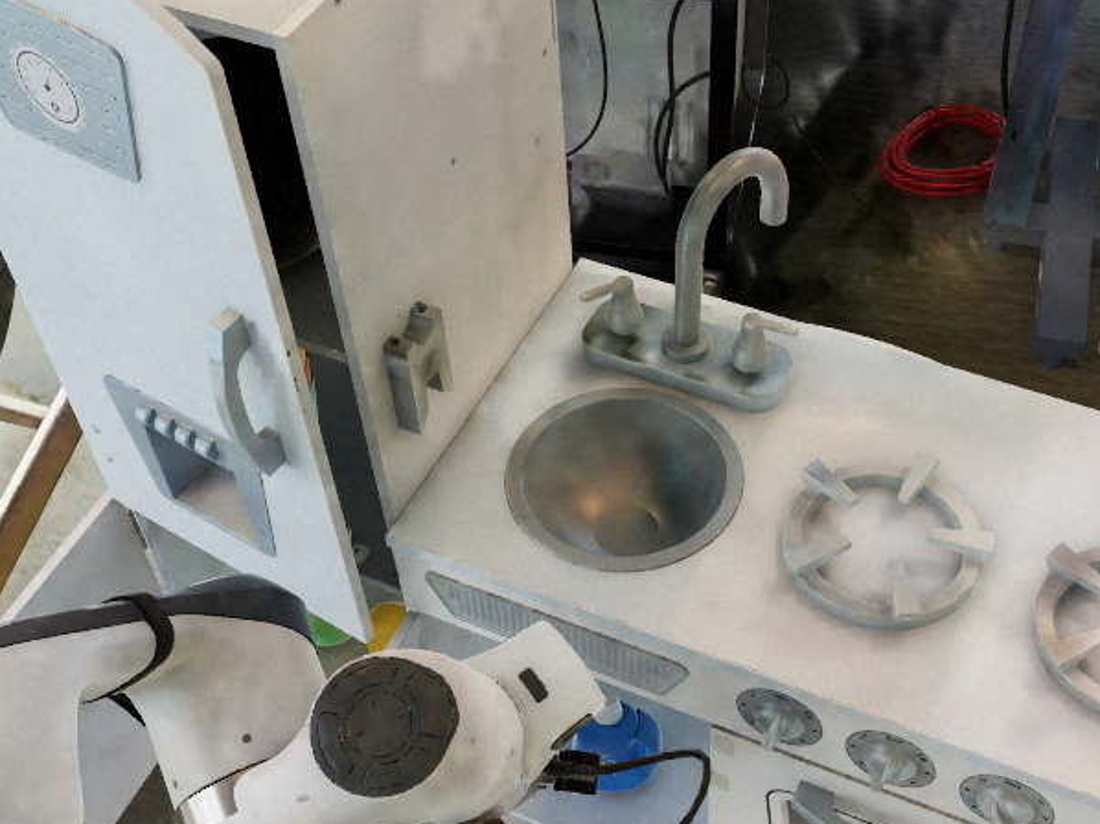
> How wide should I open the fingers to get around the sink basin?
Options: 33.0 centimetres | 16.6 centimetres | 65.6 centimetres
16.6 centimetres
